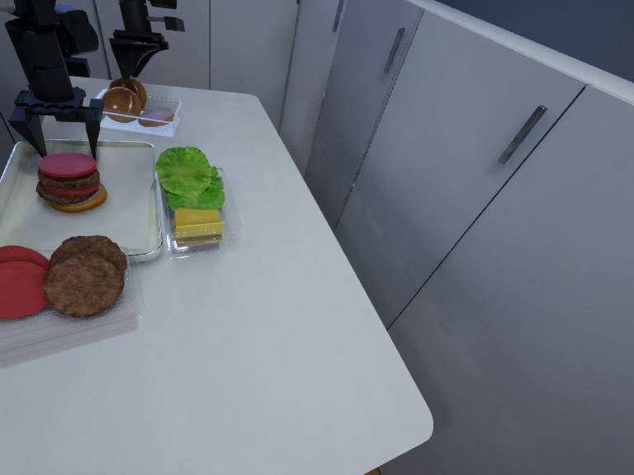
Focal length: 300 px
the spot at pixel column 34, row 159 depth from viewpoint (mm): 645
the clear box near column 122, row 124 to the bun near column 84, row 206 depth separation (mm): 217
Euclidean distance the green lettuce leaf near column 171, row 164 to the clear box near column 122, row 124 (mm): 311
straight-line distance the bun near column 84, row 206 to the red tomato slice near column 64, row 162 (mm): 84
